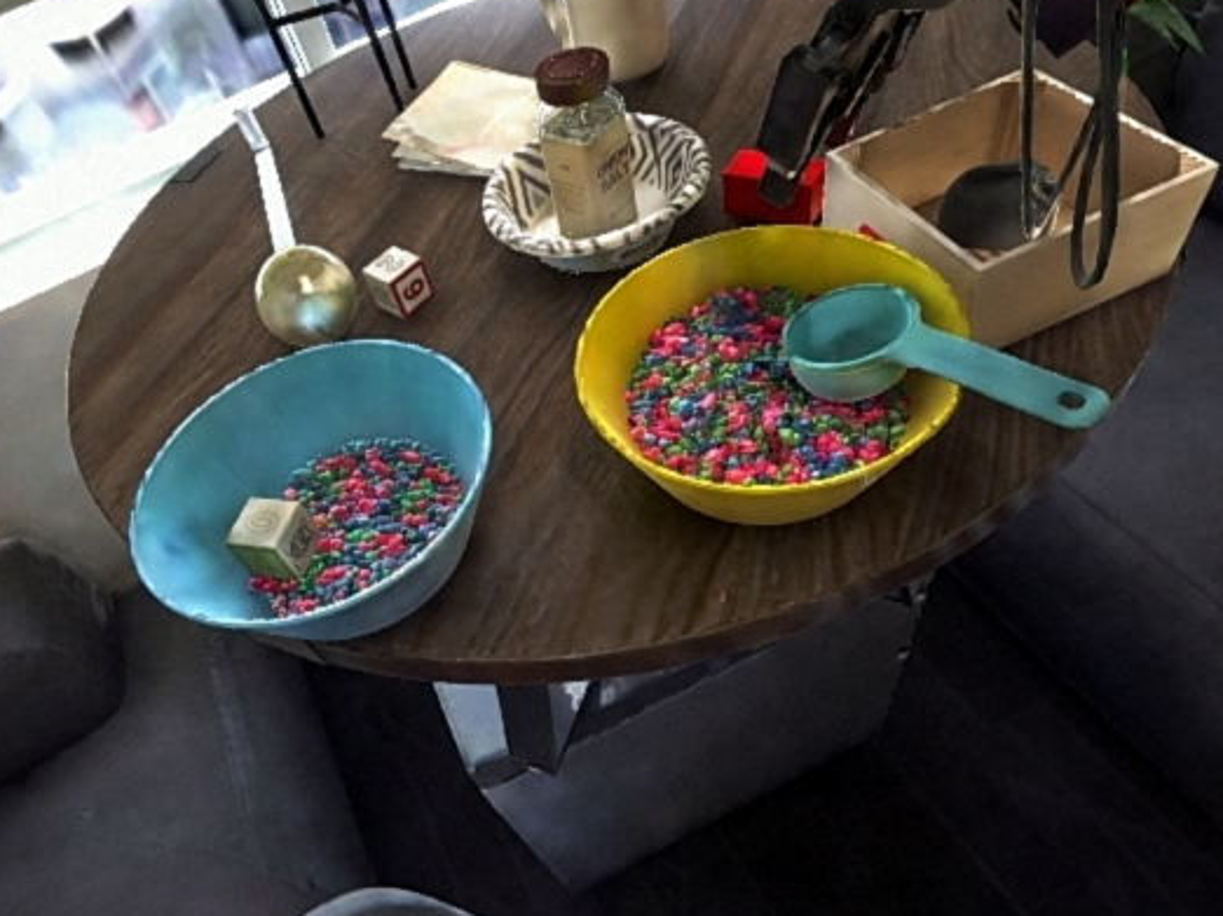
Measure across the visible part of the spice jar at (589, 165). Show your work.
Actual size ≈ 5.4 cm
Endpoints: (545, 175), (630, 156)
Size in pixels = √((630 − 545)² + (175 − 156)²) = 87 px
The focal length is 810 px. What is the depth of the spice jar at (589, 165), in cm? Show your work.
Depth = focal length × actual size ÷ size in pixels = 810 × 5.4 ÷ 87 = 50.3 cm
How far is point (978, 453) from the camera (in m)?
0.395
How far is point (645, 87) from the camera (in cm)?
65.7
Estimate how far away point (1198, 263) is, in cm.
126.8
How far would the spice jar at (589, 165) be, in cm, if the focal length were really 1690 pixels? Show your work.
Depth = focal length × actual size ÷ size in pixels = 1690 × 5.4 ÷ 87 = 104.9 cm
